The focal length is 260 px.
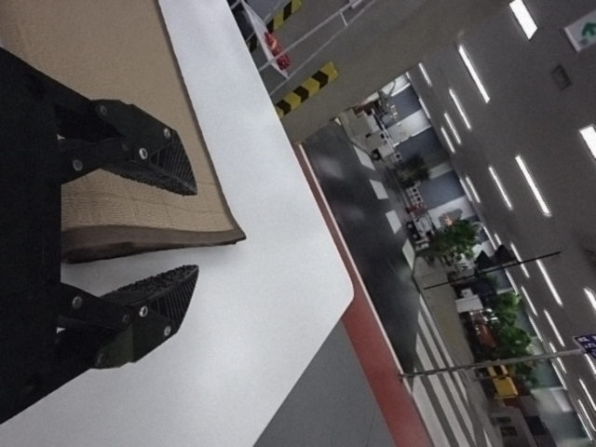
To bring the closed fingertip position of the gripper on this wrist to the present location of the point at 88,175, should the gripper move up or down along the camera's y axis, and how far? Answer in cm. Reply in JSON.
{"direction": "up", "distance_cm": 3.7}

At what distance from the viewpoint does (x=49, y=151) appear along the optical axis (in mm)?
65

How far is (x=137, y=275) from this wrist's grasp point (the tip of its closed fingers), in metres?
0.06

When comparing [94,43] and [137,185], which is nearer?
[137,185]

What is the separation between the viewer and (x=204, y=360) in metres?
0.22

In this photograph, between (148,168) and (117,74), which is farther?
(117,74)

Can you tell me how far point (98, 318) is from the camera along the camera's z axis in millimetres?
94

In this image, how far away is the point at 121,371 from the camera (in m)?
0.17

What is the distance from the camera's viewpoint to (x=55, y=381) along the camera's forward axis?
8.3 centimetres

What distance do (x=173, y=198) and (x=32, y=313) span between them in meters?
0.20

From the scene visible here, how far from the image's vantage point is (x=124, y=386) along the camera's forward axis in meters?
0.17

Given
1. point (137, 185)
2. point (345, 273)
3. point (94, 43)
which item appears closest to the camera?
point (137, 185)

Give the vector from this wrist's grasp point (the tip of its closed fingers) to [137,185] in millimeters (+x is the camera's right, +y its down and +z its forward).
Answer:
(-52, -35, 16)

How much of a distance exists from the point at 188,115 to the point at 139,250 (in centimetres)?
18.9

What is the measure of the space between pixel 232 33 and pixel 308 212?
42.2 centimetres

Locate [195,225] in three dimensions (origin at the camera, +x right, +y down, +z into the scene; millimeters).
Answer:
(-97, 2, 249)

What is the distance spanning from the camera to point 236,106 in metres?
0.45

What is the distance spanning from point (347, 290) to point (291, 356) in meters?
0.24

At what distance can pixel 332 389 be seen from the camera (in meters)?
1.70

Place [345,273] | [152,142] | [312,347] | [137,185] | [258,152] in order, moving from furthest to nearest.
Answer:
[345,273], [258,152], [312,347], [137,185], [152,142]

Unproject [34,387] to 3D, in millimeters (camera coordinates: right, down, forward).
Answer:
(-62, 39, 62)

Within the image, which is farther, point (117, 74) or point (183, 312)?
point (117, 74)

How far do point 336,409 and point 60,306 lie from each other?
1.96m

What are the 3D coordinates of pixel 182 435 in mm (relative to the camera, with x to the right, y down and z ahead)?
(-81, 149, 185)

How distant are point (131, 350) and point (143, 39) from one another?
344 mm

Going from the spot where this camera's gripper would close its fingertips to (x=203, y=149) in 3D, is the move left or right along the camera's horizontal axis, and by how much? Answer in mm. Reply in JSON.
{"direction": "left", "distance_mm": 34}

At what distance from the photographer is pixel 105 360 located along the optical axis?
0.10 meters
